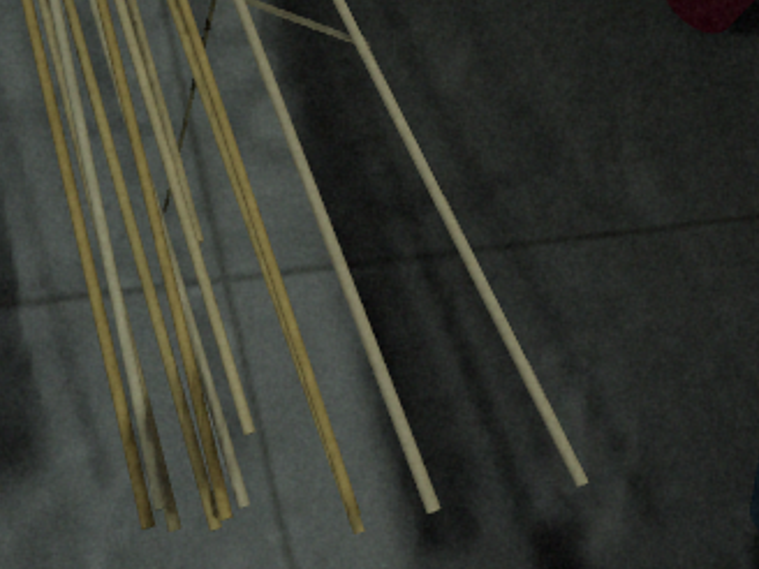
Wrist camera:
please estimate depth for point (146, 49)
23.9 centimeters.
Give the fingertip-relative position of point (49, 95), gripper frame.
Left: 8.2 centimeters, up: 1.3 centimeters, forward: 14.9 centimeters.
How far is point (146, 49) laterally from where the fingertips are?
Left: 6.0 centimeters.
